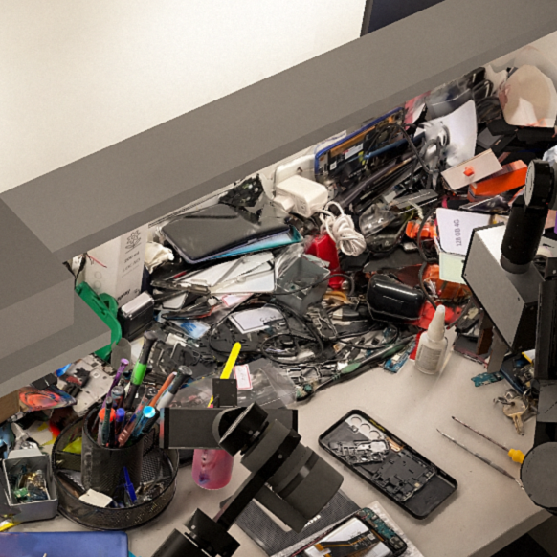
1. I need to know if the point at (77, 285) is closer than 3.4 metres to the camera. Yes or no?
Yes
2. what is distance of the black phone housing at pixel (402, 487) to the camera
2.0 metres
3. Compute the depth of the grey parts bin at pixel (40, 461) in camera coordinates.
1.9 metres
4. i need the depth for the point at (210, 411)
1.7 metres
5. Is the opened phone at pixel (336, 550) nearer the camera than the point at (206, 231), or is it the reverse?
The opened phone at pixel (336, 550)
6. Depth check: which is nearer the camera, the point at (234, 499) or the point at (296, 283)?
The point at (234, 499)
